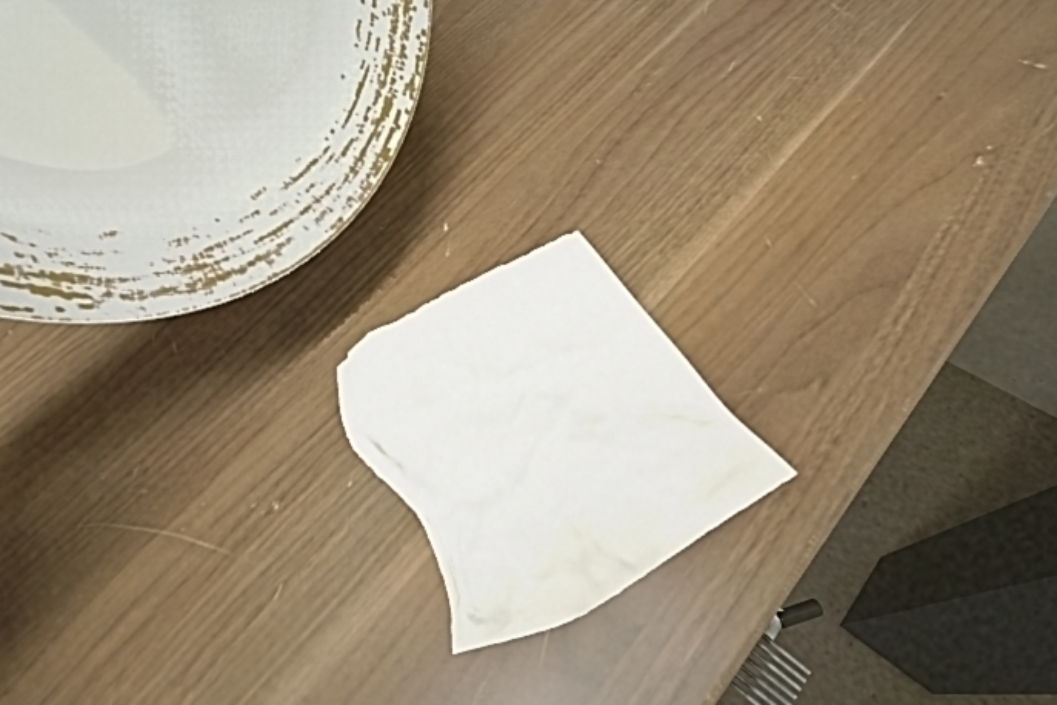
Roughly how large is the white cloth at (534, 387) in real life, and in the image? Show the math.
Physical span ≈ 15.0 cm
Endpoints: (477, 277), (634, 581)
Span in the image = √((634 − 477)² + (581 − 277)²) = 342 px
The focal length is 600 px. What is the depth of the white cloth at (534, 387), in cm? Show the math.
Distance from the camera = focal length × physical span ÷ span in the image = 600 × 15.0 ÷ 342 = 26.3 cm
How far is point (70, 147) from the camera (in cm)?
19.8
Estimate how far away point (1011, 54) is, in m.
0.336
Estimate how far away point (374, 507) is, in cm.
25.9
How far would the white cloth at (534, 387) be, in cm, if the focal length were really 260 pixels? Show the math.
Distance from the camera = focal length × physical span ÷ span in the image = 260 × 15.0 ÷ 342 = 11.4 cm
